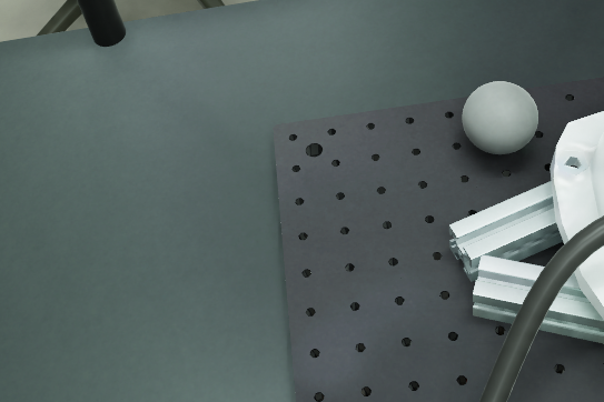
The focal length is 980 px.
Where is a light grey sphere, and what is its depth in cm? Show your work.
Position in the image: (499, 112)
Opposite edges: (461, 117), (538, 117)
Size in pixels = 538 - 461 = 77 px
True size: about 4.4 cm
Depth = focal length * true size / size in pixels = 980 * 4.4 / 77 = 56.0 cm
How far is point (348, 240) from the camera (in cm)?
58.6
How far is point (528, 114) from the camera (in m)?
0.571
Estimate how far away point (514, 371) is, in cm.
46.5
